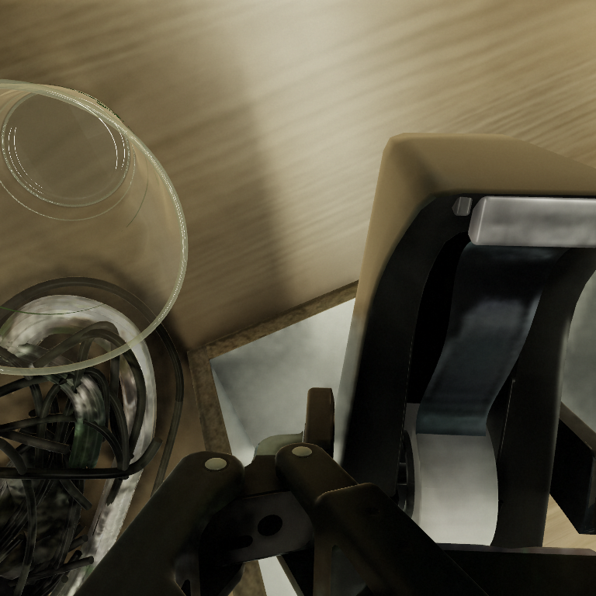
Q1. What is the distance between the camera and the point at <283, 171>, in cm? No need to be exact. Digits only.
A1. 29

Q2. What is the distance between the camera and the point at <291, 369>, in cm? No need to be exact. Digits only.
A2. 34

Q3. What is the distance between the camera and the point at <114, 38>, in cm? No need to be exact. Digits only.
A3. 23

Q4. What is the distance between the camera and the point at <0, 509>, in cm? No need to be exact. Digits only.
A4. 33

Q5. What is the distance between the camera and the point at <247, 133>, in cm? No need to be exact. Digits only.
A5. 27

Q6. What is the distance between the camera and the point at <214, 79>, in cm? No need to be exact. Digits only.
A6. 25

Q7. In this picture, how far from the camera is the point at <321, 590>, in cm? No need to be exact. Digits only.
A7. 10

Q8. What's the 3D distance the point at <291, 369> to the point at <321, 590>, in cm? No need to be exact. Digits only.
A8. 24

